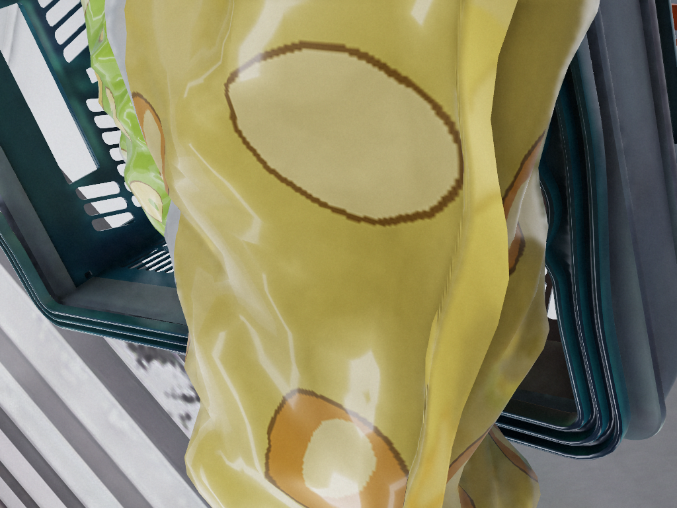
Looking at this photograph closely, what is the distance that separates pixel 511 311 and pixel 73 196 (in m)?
0.33

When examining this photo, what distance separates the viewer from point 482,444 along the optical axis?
0.12m

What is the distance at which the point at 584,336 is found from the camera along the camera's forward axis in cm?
16.3

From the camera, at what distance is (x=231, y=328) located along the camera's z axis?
0.10 metres

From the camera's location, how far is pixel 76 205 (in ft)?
1.24

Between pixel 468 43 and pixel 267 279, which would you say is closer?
pixel 468 43

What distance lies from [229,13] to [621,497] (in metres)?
1.65

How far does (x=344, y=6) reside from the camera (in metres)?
0.06

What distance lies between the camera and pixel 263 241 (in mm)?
83

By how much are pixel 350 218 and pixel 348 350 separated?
0.048 ft

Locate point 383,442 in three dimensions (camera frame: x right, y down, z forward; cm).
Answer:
(0.5, 2.0, 8.0)

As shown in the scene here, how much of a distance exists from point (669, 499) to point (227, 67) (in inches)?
62.92

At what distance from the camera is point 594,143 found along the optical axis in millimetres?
140

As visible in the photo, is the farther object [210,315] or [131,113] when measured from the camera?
[131,113]

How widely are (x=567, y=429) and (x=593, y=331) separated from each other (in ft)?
0.10

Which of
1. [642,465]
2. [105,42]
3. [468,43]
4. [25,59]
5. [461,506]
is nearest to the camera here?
[468,43]

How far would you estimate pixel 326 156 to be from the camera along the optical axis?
70mm

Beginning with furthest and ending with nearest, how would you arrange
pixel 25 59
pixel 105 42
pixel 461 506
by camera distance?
pixel 25 59 > pixel 105 42 > pixel 461 506

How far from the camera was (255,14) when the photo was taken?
68 millimetres

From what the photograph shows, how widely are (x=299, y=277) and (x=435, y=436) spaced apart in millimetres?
23

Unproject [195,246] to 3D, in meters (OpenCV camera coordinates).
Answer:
(-0.021, -0.001, 0.108)

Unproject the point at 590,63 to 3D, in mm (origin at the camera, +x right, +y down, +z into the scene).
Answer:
(46, -35, 136)
